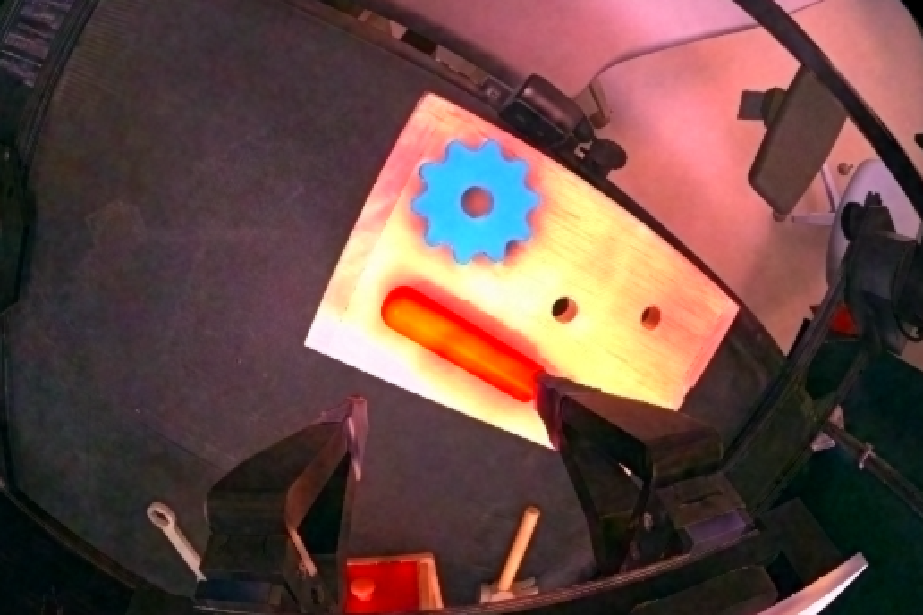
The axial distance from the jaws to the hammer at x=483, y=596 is 8.6 cm.
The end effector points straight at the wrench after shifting 31.8 cm left and 24.9 cm down.
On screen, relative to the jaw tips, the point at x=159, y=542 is lower.
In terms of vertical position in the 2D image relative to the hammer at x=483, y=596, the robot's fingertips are further up.
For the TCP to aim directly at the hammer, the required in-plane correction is 5.5 cm right and 37.1 cm down.
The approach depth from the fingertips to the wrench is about 12.2 cm.
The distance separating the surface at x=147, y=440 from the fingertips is 37.1 cm.
